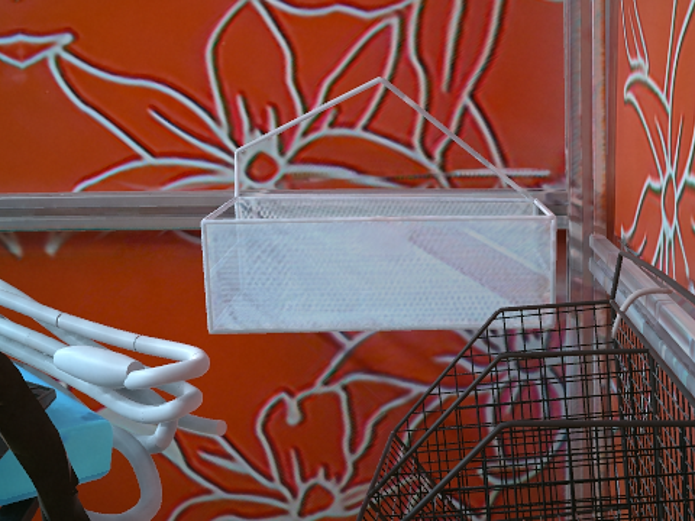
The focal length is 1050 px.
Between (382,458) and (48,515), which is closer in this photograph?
(48,515)

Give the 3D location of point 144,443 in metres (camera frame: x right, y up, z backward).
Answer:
(-0.076, -0.068, -0.392)

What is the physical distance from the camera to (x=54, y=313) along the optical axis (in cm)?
44.5

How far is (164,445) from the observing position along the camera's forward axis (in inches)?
15.14

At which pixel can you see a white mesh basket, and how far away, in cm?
[419,252], 73.7 cm

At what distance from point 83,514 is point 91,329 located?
0.710ft

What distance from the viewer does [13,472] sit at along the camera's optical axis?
0.349 meters

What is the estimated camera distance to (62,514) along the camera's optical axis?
0.221 m

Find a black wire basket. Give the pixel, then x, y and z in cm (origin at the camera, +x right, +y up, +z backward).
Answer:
(658, 431), at (14.7, -8.1, -49.3)

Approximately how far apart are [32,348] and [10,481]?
10.3 centimetres

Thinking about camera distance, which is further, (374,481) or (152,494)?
(374,481)

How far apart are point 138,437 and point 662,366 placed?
8.91 inches

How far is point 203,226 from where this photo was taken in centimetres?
74.4

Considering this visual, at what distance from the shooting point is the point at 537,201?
0.826 meters

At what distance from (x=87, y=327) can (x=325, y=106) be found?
40.7cm

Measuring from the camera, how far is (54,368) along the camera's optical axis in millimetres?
439

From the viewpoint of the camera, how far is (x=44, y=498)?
216mm

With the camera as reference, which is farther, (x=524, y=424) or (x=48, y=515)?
(x=524, y=424)

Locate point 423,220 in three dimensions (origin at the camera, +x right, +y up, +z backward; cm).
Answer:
(5.3, 2.8, -73.2)
